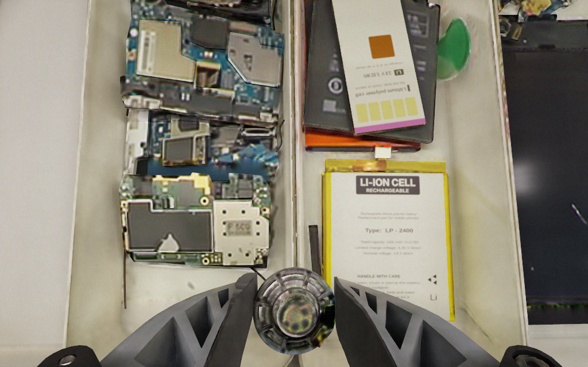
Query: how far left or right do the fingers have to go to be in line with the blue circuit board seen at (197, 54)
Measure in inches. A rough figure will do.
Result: Lining my fingers up with the blue circuit board seen at (197, 54) takes a sideways move of 2 inches to the left.
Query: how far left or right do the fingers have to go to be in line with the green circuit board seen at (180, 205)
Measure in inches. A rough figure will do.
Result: Lining my fingers up with the green circuit board seen at (180, 205) takes a sideways move of 2 inches to the left.
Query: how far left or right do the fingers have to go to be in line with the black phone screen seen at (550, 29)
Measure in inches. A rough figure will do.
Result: Lining my fingers up with the black phone screen seen at (550, 29) takes a sideways move of 6 inches to the right.
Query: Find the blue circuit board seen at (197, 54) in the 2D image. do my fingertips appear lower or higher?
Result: The fingertips are lower in the 2D image.
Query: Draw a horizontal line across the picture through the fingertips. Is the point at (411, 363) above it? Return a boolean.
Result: False.
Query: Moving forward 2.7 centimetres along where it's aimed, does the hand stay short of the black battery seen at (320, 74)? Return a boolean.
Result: True
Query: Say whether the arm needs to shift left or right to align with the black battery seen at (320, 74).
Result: With the gripper as reference, the black battery seen at (320, 74) sits to the right.
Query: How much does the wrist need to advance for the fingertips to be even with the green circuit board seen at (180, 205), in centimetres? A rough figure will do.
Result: The approach depth from the fingertips to the green circuit board seen at (180, 205) is about 4 centimetres.
